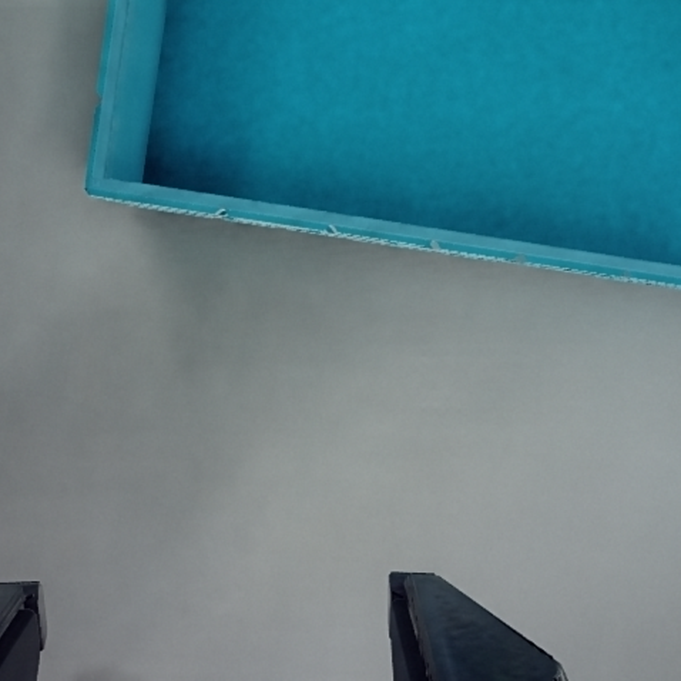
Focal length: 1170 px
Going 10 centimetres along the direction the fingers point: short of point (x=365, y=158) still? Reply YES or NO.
NO

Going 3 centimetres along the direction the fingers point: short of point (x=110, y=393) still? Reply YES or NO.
YES

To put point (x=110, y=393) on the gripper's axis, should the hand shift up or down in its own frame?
down

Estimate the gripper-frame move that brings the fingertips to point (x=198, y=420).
0.7 centimetres left, 2.4 centimetres down, 5.5 centimetres forward

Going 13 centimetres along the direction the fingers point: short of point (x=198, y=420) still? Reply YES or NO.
NO

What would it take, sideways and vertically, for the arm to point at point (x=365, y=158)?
1.4 centimetres right, 0.6 centimetres up

